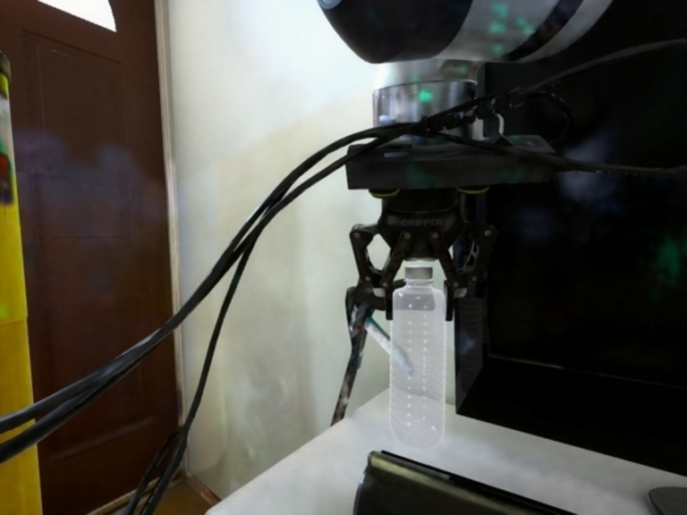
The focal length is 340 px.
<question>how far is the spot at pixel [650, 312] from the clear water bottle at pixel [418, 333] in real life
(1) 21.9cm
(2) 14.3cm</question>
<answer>1</answer>
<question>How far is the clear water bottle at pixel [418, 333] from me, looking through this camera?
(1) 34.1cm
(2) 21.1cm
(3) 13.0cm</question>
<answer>1</answer>
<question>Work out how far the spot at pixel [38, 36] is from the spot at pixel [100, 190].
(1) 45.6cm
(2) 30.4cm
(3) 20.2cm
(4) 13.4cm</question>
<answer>1</answer>
